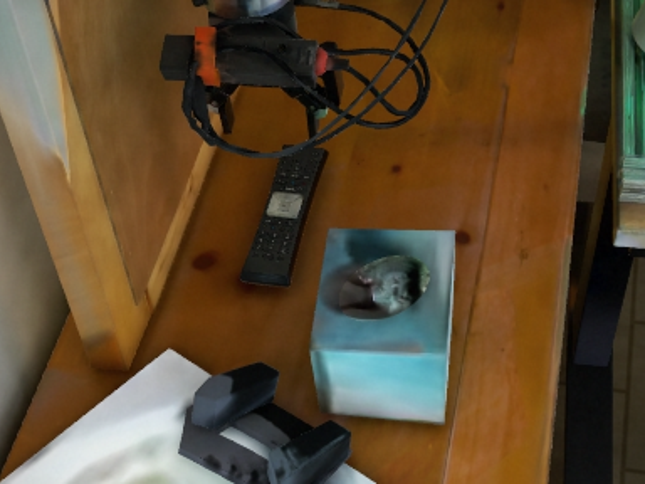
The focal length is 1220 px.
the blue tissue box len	17.3 centimetres
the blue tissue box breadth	11.8 centimetres
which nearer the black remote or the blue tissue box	The blue tissue box
